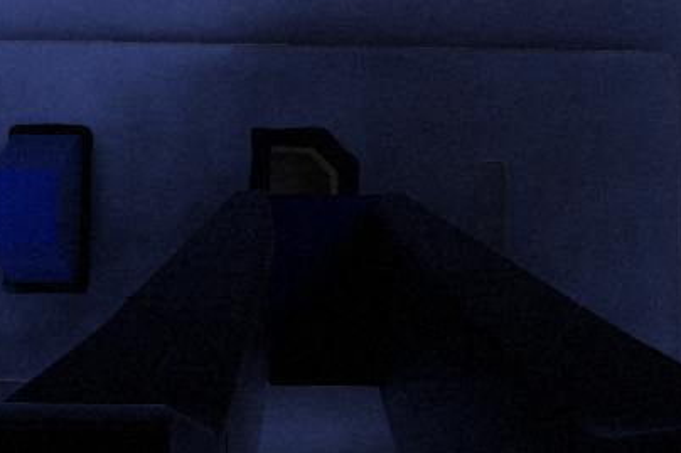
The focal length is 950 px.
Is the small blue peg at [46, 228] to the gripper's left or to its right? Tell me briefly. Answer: Easy: left.
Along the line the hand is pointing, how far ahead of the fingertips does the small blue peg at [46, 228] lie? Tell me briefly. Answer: 0.7 cm more.
